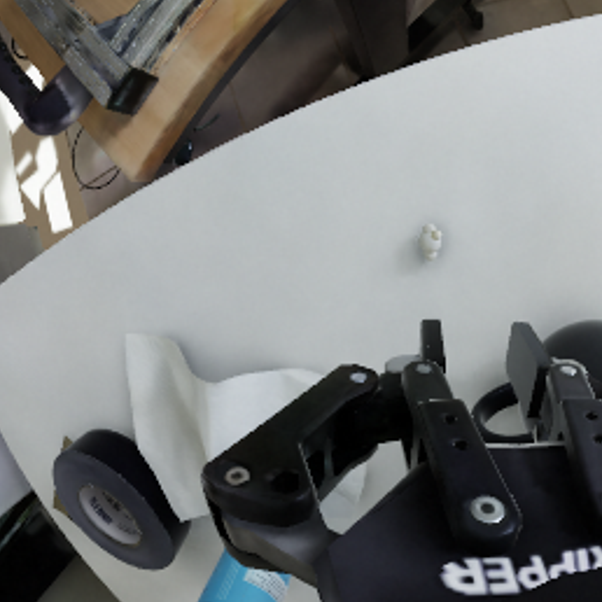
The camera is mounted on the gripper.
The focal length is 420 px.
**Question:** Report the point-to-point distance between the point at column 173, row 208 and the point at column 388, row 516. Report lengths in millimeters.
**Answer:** 300

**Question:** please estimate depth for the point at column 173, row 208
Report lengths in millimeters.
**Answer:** 323

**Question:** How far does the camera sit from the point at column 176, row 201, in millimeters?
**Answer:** 321

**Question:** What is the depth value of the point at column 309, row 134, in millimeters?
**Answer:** 281

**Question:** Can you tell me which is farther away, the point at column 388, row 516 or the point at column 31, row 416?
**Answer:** point at column 31, row 416

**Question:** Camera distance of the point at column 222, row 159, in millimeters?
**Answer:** 302

